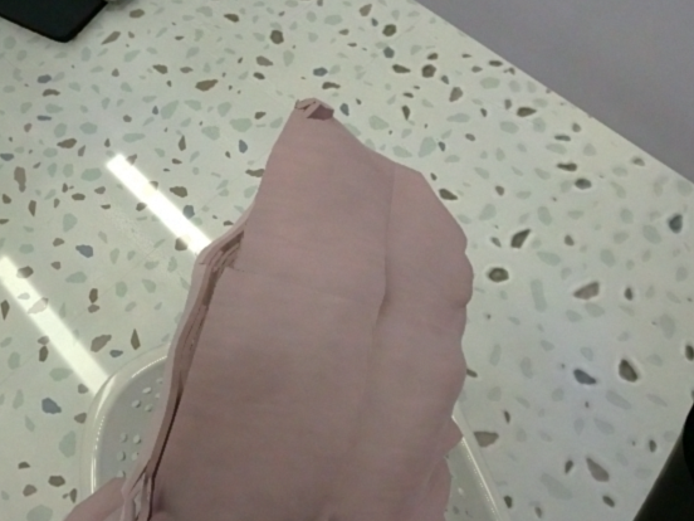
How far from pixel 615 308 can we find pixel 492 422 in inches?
6.20

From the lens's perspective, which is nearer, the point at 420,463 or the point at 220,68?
the point at 420,463

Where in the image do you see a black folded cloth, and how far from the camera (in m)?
(54, 16), 0.472 m

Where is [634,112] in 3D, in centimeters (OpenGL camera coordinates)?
(28.2, 15.0, -50.1)

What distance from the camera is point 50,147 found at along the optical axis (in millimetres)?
436

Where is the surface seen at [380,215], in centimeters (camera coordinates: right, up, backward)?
(0.8, 1.4, -13.7)

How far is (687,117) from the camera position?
1.554 feet

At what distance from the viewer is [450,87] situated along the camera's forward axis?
510 millimetres

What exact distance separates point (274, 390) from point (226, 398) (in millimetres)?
11

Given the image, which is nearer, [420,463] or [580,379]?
[420,463]

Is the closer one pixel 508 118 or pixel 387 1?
pixel 508 118

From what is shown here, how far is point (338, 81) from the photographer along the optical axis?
499 millimetres

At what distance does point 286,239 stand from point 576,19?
479 millimetres

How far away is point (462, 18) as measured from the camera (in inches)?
21.40

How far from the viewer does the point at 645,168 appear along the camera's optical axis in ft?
1.637

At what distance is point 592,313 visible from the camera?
44.1 cm

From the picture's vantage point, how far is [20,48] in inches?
18.62

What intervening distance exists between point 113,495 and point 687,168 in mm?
579
